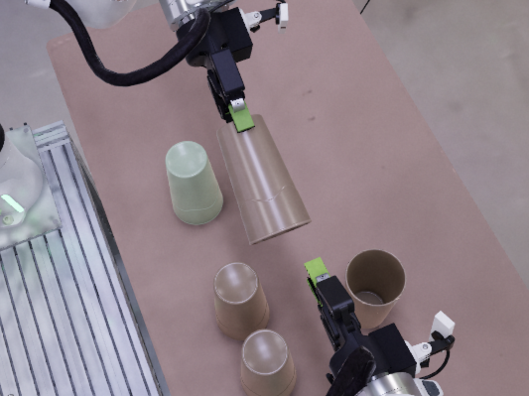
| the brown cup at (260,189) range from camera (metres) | 0.960 |
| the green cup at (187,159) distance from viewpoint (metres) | 1.168 |
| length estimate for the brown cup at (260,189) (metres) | 0.145 |
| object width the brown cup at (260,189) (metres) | 0.075 |
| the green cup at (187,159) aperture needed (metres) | 0.080 |
